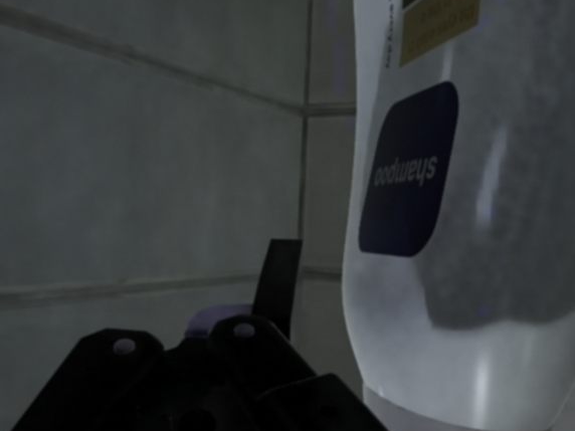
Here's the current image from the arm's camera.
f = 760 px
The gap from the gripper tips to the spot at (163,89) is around 127 millimeters.
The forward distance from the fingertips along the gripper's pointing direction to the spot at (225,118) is 124 millimeters.
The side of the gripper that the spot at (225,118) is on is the left.
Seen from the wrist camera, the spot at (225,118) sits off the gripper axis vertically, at 2 millimeters up.
